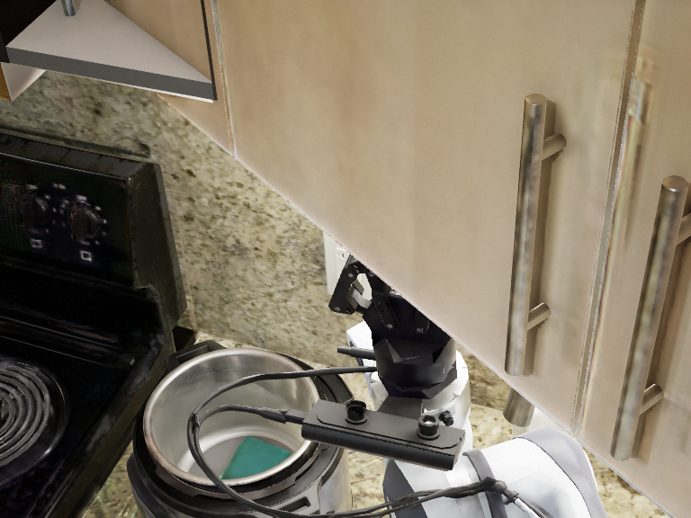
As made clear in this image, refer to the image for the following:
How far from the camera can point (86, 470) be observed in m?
1.408

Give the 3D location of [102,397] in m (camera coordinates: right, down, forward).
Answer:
(-0.323, 0.183, 1.487)

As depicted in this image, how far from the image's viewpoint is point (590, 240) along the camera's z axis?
637mm

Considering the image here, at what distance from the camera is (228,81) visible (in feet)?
3.038

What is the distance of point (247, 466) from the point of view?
1348 millimetres

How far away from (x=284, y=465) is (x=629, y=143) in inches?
27.93

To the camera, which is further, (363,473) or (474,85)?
(363,473)

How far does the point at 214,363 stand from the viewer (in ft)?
4.341

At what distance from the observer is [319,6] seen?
760 mm

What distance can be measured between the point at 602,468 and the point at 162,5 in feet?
2.735

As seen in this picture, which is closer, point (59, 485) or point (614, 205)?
point (614, 205)

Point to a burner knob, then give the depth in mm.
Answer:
(77, 220), 1390 mm

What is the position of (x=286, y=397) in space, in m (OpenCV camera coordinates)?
(-0.071, 0.165, 1.344)

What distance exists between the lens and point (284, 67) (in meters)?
0.838

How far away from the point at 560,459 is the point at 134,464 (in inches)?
20.14

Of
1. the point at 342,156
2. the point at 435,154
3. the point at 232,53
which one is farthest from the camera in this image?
the point at 232,53

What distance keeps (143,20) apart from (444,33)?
1.421ft

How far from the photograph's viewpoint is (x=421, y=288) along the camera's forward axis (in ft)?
2.686
